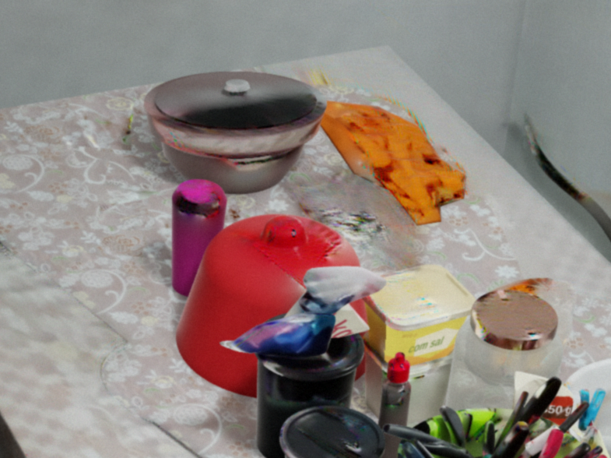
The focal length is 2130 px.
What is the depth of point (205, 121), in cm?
297.8
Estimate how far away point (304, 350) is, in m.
2.485
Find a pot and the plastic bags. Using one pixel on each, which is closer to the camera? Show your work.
Pot: pixel (257, 118), depth ~ 298.9 cm
Plastic bags: pixel (316, 302), depth ~ 245.9 cm
Depths: 245.9 < 298.9
Closer to the camera: plastic bags
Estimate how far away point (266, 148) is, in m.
2.983
